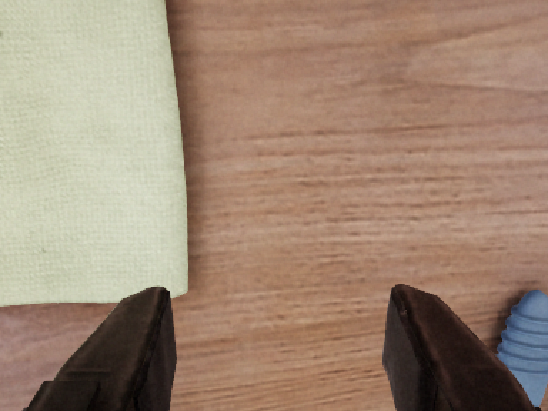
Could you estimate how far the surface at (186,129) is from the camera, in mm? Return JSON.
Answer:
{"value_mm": 181}
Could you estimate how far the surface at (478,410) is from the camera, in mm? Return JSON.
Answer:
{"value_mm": 88}
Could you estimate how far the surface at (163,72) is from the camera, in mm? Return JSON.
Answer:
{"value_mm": 165}
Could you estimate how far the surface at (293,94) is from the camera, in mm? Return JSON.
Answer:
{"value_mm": 179}
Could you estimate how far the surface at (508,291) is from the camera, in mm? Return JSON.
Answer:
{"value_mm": 211}
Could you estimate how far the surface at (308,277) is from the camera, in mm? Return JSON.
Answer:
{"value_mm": 203}
